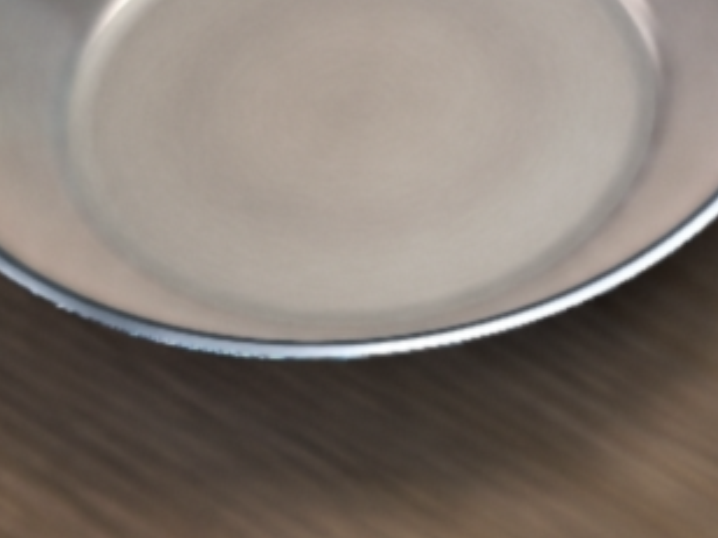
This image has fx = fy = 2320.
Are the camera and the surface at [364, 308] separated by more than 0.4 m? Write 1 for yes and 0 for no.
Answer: 0
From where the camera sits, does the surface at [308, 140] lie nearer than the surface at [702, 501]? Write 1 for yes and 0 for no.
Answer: 0
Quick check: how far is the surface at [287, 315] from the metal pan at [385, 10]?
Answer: 0.063 m
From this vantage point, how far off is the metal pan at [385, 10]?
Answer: 0.364 m
